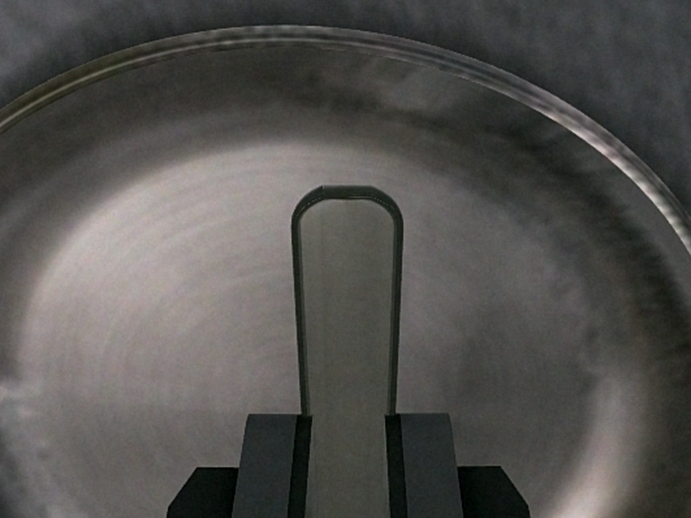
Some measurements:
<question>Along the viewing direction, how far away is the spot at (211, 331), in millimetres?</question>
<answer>158 millimeters.</answer>
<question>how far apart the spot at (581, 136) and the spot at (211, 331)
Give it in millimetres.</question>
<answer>68 millimeters.</answer>
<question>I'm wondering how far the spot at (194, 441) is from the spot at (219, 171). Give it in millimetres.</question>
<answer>53 millimeters.</answer>
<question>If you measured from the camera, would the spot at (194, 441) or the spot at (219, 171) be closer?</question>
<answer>The spot at (219, 171).</answer>
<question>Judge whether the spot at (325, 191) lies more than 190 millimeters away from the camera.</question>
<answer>No.</answer>
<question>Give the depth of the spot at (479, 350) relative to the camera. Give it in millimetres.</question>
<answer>159 millimeters.</answer>
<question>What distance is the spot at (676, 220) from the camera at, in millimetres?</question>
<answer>131 millimeters.</answer>
